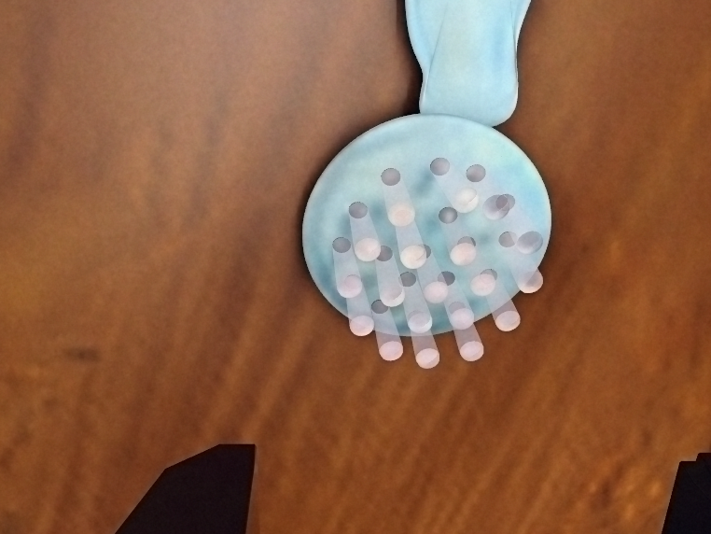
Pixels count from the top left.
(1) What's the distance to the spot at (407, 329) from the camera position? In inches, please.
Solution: Roughly 5.2 inches
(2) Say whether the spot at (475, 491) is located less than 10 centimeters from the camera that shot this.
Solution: No
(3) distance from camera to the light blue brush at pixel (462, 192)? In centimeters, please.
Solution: Roughly 10.3 centimeters
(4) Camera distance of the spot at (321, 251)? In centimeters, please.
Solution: Roughly 12.3 centimeters
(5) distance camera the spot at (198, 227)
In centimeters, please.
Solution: Roughly 12.8 centimeters
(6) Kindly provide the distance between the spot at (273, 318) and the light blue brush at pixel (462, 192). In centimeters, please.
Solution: Roughly 5.2 centimeters
